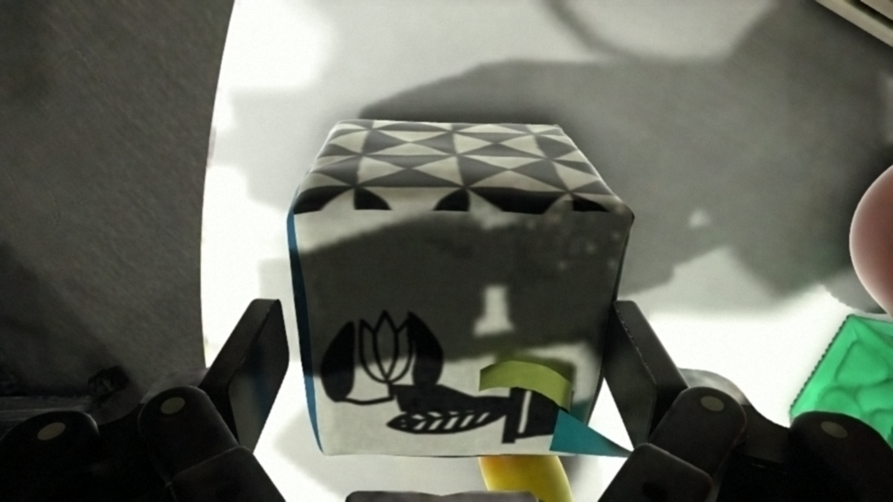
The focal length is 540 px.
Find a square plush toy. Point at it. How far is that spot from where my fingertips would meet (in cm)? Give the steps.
Where the fingertips would meet: pixel (443, 301), depth: about 15.7 cm
Square plush toy: pixel (403, 227), depth: about 12.2 cm
Forward = object depth - fingertip depth = 12.2 - 15.7 = -3.5 cm
Right of the fingertips: about -0.9 cm
Down from the fingertips: about -2.0 cm
Distance = sqrt(forward^2 + right^2 + down^2) = sqrt((-3.5)^2 + (-0.9)^2 + (-2.0)^2) = 4.1 cm
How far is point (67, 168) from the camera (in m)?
0.969
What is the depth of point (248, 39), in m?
0.183
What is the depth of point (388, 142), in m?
0.157
